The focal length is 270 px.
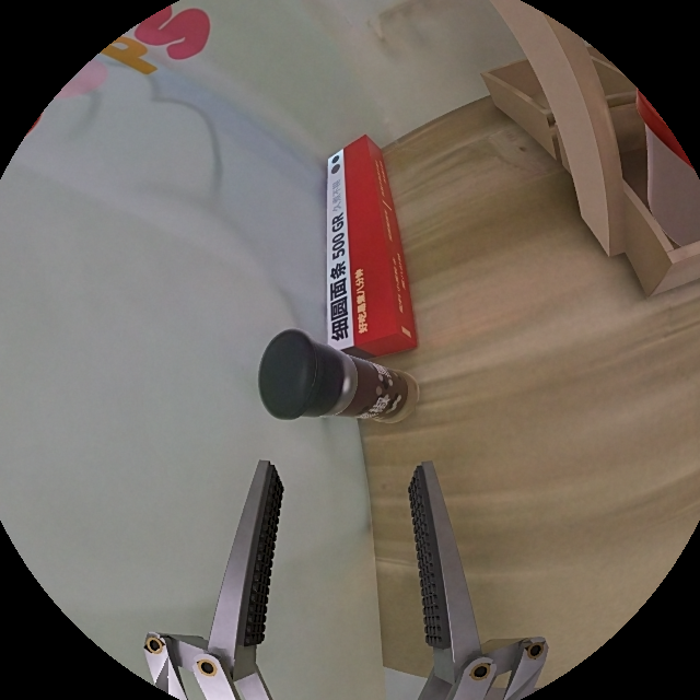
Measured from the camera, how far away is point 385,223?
21.3 centimetres

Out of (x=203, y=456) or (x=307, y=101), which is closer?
(x=203, y=456)

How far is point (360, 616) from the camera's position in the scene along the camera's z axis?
0.14 m

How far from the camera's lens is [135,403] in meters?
0.08

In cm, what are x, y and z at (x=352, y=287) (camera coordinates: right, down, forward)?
(0.2, -5.0, 21.1)

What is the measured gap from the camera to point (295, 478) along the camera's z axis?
5.93 inches

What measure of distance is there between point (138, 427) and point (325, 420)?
13.4 cm

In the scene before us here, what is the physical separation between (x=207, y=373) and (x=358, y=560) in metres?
0.17

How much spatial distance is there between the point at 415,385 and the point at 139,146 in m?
0.25

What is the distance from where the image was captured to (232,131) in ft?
0.57

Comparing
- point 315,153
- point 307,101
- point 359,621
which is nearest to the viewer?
point 359,621

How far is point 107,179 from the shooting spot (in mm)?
81

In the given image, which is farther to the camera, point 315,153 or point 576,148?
point 315,153

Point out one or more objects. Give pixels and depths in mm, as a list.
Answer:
- spice jar (381,393): 150 mm
- red pasta box (360,276): 208 mm

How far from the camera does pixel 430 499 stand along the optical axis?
3.32 inches

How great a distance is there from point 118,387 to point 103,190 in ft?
0.35

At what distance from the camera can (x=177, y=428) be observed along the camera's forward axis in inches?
3.81

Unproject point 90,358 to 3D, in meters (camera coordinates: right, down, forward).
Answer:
(-0.099, 0.003, 0.068)
